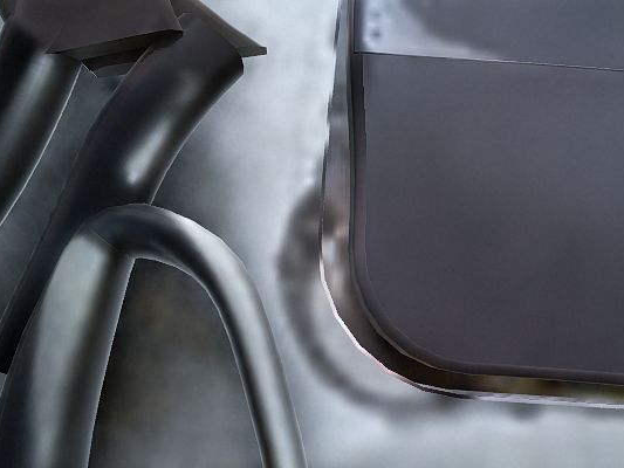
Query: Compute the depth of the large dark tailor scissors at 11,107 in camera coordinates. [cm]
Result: About 9.0 cm from the camera.
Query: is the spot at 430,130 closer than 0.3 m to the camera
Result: yes
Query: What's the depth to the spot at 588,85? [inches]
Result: Estimated at 4.4 in.
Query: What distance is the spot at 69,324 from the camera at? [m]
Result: It's roughly 0.084 m from the lens.
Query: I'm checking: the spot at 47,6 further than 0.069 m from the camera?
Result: yes
